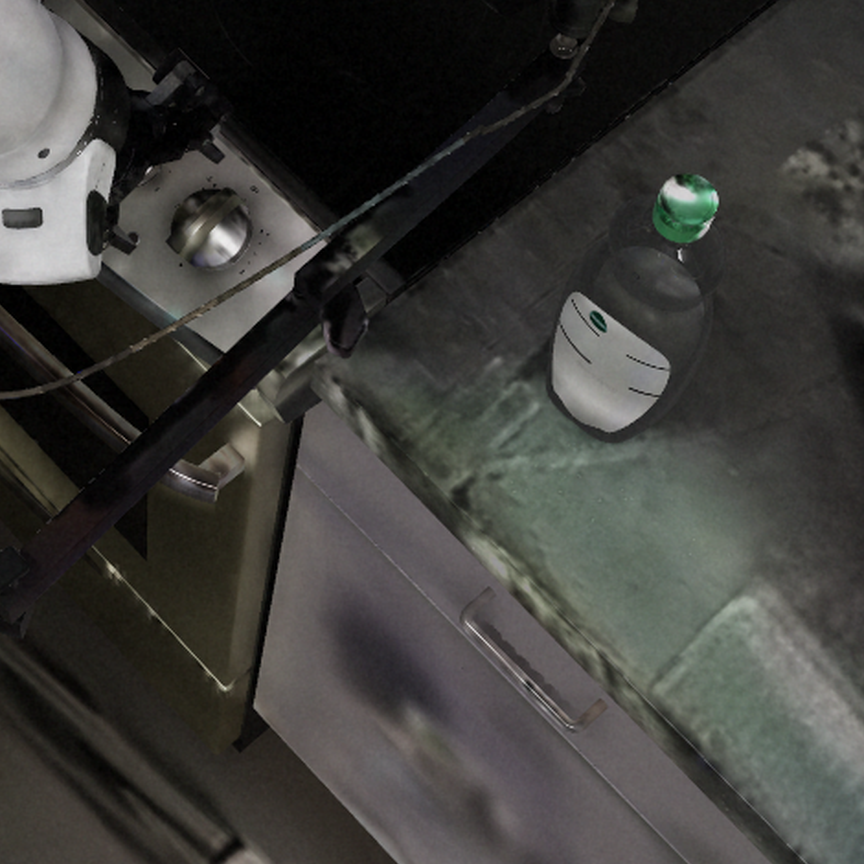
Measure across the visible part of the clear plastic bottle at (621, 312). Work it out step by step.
Physical span ≈ 8.7 cm
Edge pixels: (566, 285), (703, 354)
Span in the image = sqrt((703 - 566)^2 + (354 - 285)^2) = 153 px
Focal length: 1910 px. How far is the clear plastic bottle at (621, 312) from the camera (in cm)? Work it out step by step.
Distance from the camera = focal length * physical span / span in the image = 1910 * 8.7 / 153 = 108.6 cm
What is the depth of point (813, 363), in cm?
121.0
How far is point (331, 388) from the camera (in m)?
1.179
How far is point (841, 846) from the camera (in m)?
1.071
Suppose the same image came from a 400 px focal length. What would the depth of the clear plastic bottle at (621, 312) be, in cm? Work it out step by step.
Distance from the camera = focal length * physical span / span in the image = 400 * 8.7 / 153 = 22.7 cm
